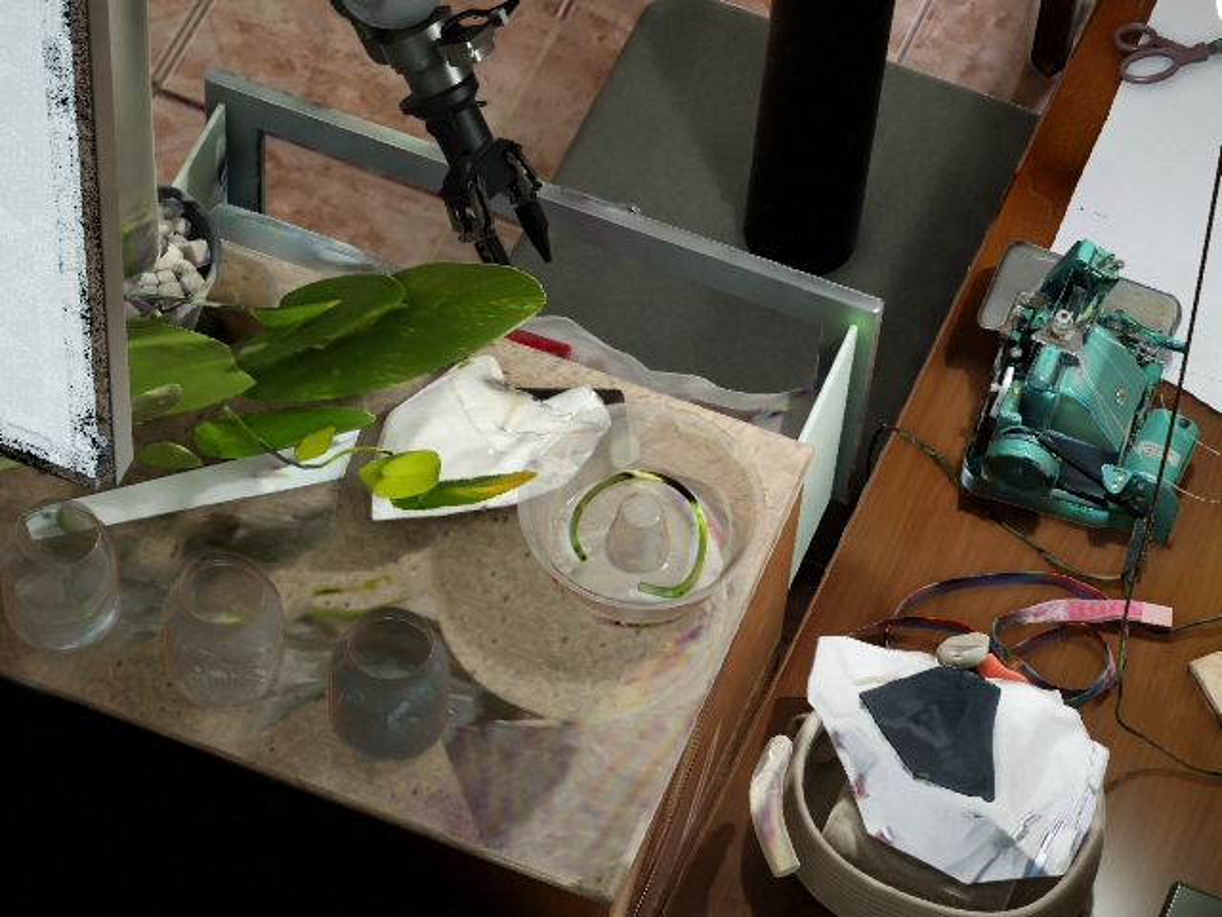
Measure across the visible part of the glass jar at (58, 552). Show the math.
Real size ≈ 14.2 cm
Edges: (55, 496), (64, 653)
Size in pixels = √((64 − 55)² + (653 − 496)²) = 157 px
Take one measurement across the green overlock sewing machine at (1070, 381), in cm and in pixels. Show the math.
Real size ≈ 27.0 cm
Edges: (1041, 513), (1100, 246)
Size in pixels = √((1100 − 1041)² + (513 − 246)²) = 273 px
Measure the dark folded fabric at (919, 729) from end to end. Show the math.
Real size ≈ 10.2 cm
Edges: (878, 727), (992, 735)
Size in pixels = √((992 − 878)² + (735 − 727)²) = 114 px
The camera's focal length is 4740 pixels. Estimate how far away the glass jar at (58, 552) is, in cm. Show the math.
Depth = focal length × real size ÷ size in pixels = 4740 × 14.2 ÷ 157 = 428.7 cm
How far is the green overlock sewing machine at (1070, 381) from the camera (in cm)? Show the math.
Depth = focal length × real size ÷ size in pixels = 4740 × 27.0 ÷ 273 = 468.8 cm
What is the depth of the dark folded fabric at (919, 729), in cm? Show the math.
Depth = focal length × real size ÷ size in pixels = 4740 × 10.2 ÷ 114 = 424.1 cm
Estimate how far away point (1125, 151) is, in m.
4.784
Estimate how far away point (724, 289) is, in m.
4.522
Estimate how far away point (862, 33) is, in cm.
496.2
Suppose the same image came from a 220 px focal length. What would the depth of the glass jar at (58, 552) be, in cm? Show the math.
Depth = focal length × real size ÷ size in pixels = 220 × 14.2 ÷ 157 = 19.9 cm
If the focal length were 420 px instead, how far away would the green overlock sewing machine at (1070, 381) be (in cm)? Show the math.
Depth = focal length × real size ÷ size in pixels = 420 × 27.0 ÷ 273 = 41.5 cm
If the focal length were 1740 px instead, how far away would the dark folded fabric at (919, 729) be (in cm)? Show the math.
Depth = focal length × real size ÷ size in pixels = 1740 × 10.2 ÷ 114 = 155.7 cm
